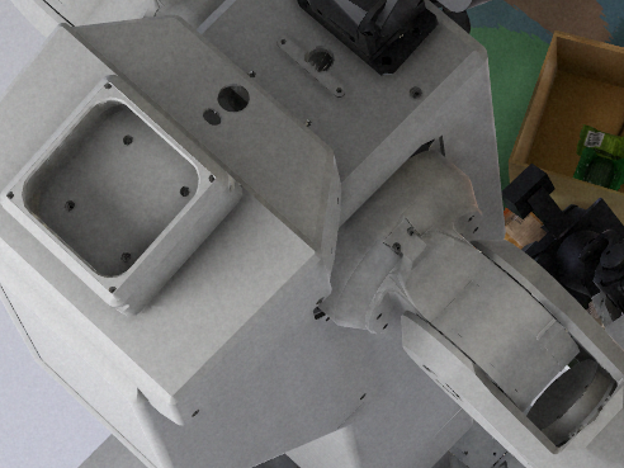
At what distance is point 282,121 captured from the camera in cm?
248.5

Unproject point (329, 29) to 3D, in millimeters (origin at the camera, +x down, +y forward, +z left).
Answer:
(-157, 2581, -13)

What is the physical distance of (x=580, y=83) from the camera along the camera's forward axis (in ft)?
10.983

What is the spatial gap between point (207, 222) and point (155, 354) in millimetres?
104

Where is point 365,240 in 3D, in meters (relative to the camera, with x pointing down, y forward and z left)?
(0.005, 2.579, -0.041)

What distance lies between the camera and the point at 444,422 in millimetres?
3248

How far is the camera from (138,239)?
2.457m

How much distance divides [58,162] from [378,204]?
262 millimetres

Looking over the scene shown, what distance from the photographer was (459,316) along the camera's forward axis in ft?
8.425

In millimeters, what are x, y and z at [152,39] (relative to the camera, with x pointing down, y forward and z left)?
(-145, 2512, 119)

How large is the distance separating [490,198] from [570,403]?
287 millimetres

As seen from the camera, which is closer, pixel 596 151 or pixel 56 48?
pixel 56 48

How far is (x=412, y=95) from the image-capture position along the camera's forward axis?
2.604m

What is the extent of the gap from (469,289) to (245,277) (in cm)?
21.6

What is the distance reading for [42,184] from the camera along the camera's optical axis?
2479 millimetres

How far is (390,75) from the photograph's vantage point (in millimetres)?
2568

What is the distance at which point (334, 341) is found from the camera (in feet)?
9.110

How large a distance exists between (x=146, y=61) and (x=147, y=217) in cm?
12.5

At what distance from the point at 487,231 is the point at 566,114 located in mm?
461
